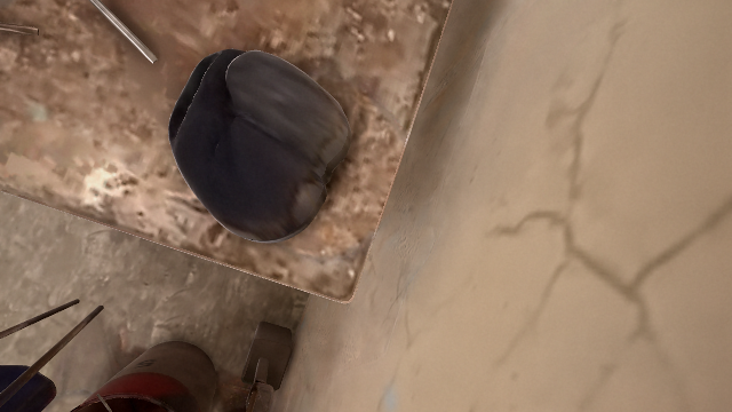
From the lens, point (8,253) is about 30.4 inches away.
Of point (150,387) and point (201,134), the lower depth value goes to point (201,134).
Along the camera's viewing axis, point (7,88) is 7.5 inches out.
